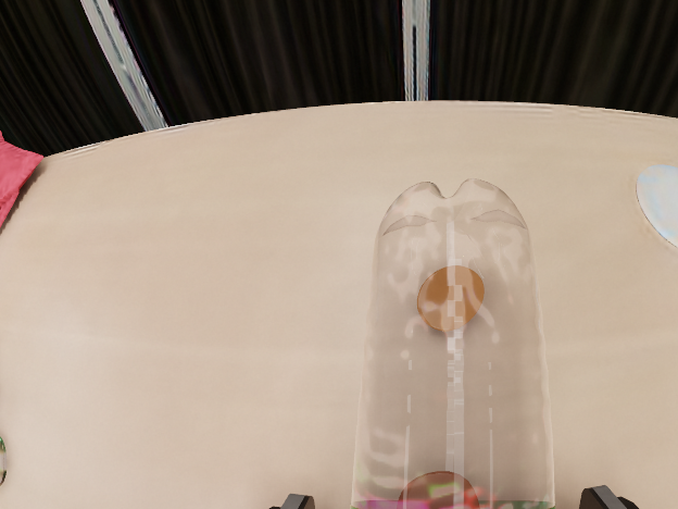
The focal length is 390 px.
At what distance from the camera does the clear bottle near x=438, y=347 appear, in cm? Return JSON.
Answer: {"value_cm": 9.9}
At what distance from the camera does point x=236, y=506 appear, in cm? Return JSON.
Answer: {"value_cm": 13.9}
At what distance from the camera does point x=551, y=377 appear, in cm? Return JSON.
Answer: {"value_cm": 14.2}
At what distance from the camera does point x=409, y=174 appear, in cm? Return JSON.
Answer: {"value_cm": 21.7}
